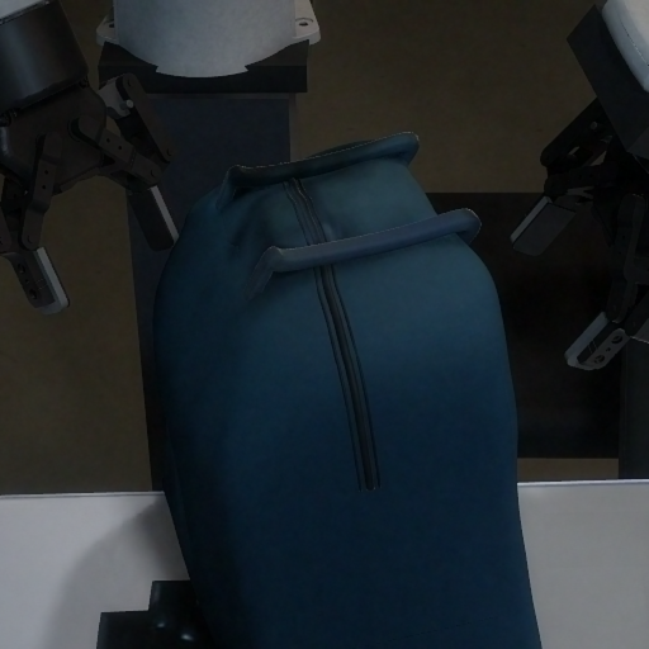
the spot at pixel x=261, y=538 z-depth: 1.0 m
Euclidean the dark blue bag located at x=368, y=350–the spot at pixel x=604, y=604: 0.3 m
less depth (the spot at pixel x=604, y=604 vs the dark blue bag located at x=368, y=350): the dark blue bag located at x=368, y=350
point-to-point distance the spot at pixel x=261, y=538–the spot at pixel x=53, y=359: 1.7 m
